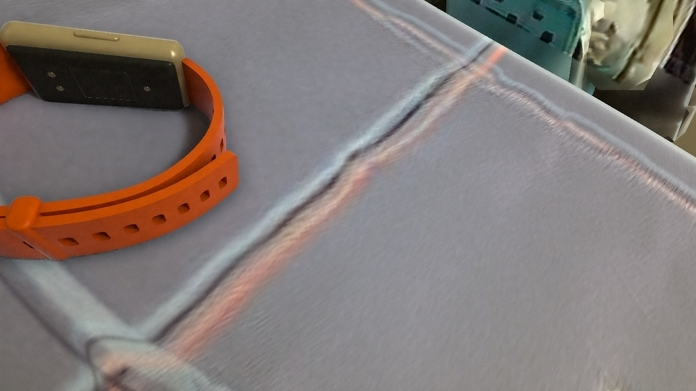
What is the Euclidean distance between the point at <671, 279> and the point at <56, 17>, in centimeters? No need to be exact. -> 25 centimeters
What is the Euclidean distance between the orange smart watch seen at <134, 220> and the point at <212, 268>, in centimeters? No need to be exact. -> 2 centimeters
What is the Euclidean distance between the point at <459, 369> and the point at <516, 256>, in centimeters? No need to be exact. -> 5 centimeters
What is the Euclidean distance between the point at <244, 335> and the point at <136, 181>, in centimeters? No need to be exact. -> 6 centimeters
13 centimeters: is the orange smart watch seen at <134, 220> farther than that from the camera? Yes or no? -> no
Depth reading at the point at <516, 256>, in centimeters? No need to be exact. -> 12 centimeters
